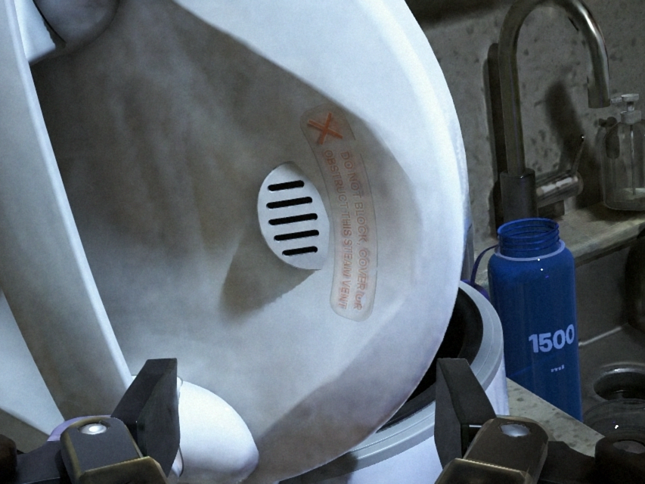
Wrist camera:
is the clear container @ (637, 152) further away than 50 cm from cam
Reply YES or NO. YES
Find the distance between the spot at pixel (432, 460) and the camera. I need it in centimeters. 37.8 cm
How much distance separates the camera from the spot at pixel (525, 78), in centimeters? 112.3 cm
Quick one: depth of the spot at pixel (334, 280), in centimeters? 26.3 cm
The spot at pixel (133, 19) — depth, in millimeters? 233 mm
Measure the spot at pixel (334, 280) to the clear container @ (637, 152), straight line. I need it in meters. 0.999 m
